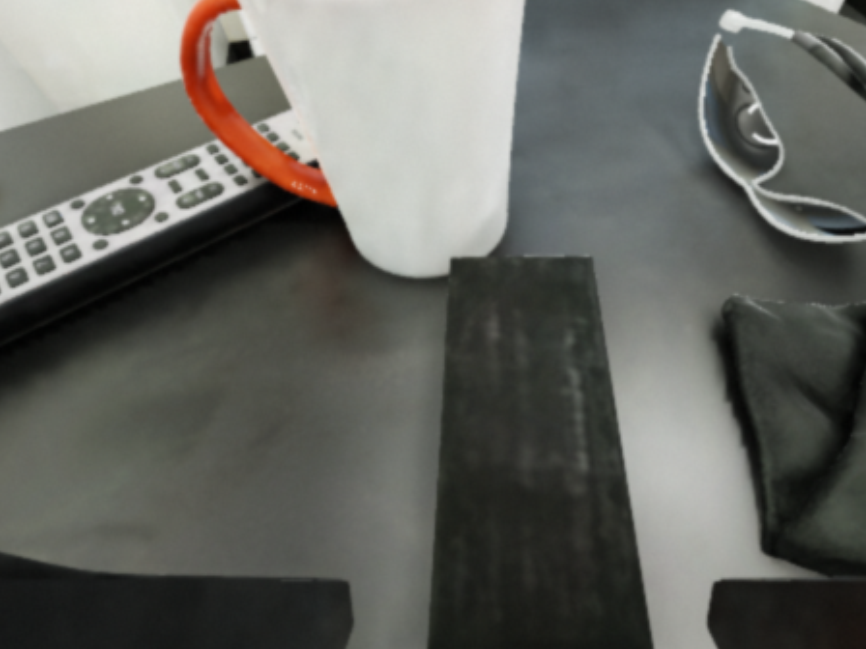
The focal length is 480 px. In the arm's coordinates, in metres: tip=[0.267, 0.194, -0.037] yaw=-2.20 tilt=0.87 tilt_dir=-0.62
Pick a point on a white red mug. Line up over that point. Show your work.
White red mug: pixel (401, 132)
Going straight down, the gripper lands at: (527, 610)
Gap right in the picture ≈ -0.036 m
Gap up in the picture ≈ 0.129 m
Picture right, in the arm's axes = (cos(yaw), sin(yaw)) = (cos(-2.20), sin(-2.20)) = (-0.589, -0.808)
Picture up, in the arm's axes = (-sin(yaw), cos(yaw)) = (0.808, -0.589)
Move = gap right × picture right + gap up × picture up = -0.036 × (-0.589, -0.808) + 0.129 × (0.808, -0.589) = (0.125, -0.047) m
Goal = tip + move = (0.267, 0.194) + (0.125, -0.047) = (0.392, 0.147) m
Distance to move = √(0.125² + (-0.047)²) = 0.134 m
Lined up before the move (within 0.02 m)? 0.134 ≥ 0.02, so no
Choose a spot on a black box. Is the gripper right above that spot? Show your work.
Black box: pixel (520, 433)
Going straight down, the gripper lands at: (527, 610)
Gap right in the picture ≈ 0.000 m
Gap up in the picture ≈ 0.046 m
Picture right, in the arm's axes = (cos(yaw), sin(yaw)) = (cos(-2.20), sin(-2.20)) = (-0.589, -0.808)
Picture up, in the arm's axes = (-sin(yaw), cos(yaw)) = (0.808, -0.589)
Move = gap right × picture right + gap up × picture up = 0.000 × (-0.589, -0.808) + 0.046 × (0.808, -0.589) = (0.037, -0.027) m
Goal = tip + move = (0.267, 0.194) + (0.037, -0.027) = (0.304, 0.167) m
Distance to move = √(0.037² + (-0.027)²) = 0.046 m
Lined up (within 0.02 m)? 0.046 ≥ 0.02, so no
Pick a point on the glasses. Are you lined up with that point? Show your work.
Glasses: pixel (739, 128)
Going straight down, the gripper lands at: (527, 610)
Gap right in the picture ≈ 0.123 m
Gap up in the picture ≈ 0.233 m
Picture right, in the arm's axes = (cos(yaw), sin(yaw)) = (cos(-2.20), sin(-2.20)) = (-0.589, -0.808)
Picture up, in the arm's axes = (-sin(yaw), cos(yaw)) = (0.808, -0.589)
Move = gap right × picture right + gap up × picture up = 0.123 × (-0.589, -0.808) + 0.233 × (0.808, -0.589) = (0.116, -0.237) m
Goal = tip + move = (0.267, 0.194) + (0.116, -0.237) = (0.383, -0.043) m
Distance to move = √(0.116² + (-0.237)²) = 0.264 m
Lined up (within 0.02 m)? 0.264 ≥ 0.02, so no
